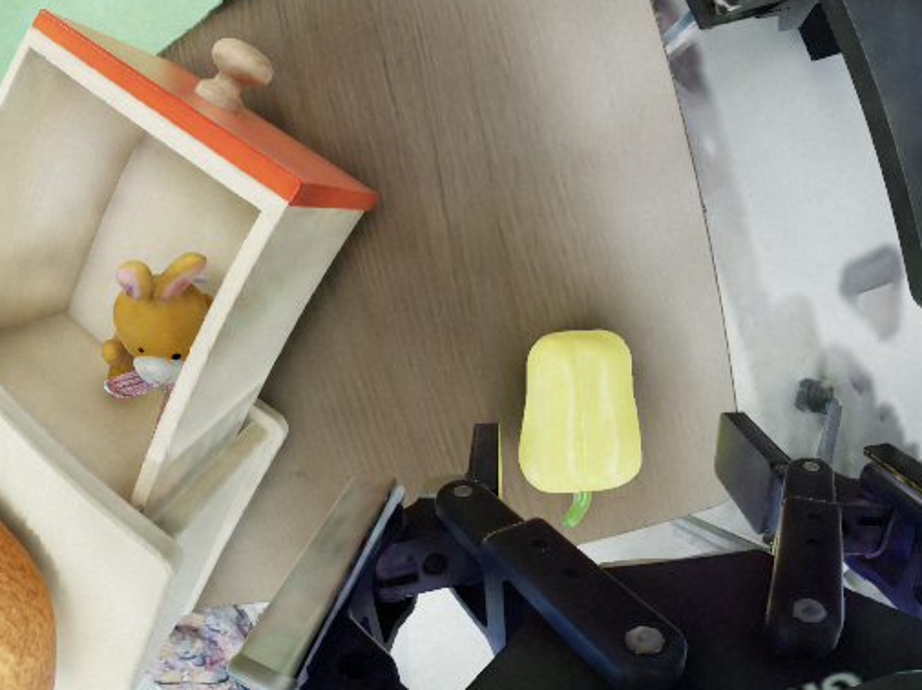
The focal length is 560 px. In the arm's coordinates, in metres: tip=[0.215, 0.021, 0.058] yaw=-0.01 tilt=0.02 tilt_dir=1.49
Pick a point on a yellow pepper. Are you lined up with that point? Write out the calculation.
Yellow pepper: pixel (568, 402)
Where the gripper would land: (598, 412)
Gap right in the image ≈ -0.010 m
Gap up in the image ≈ 0.004 m
Image right, in the arm's axes = (cos(yaw), sin(yaw)) = (cos(-0.01), sin(-0.01)) = (1.000, -0.010)
Image up, in the arm's axes = (-sin(yaw), cos(yaw)) = (0.010, 1.000)
Move = gap right * image right + gap up * image up = -0.010 * (1.000, -0.010) + 0.004 * (0.010, 1.000) = (-0.010, 0.004) m
New position = tip + move = (0.215, 0.021) + (-0.010, 0.004) = (0.205, 0.025) m
Distance to move = sqrt((-0.010)^2 + 0.004^2) = 0.011 m
Lined up (within 0.02 m)? 0.011 < 0.02, so yes
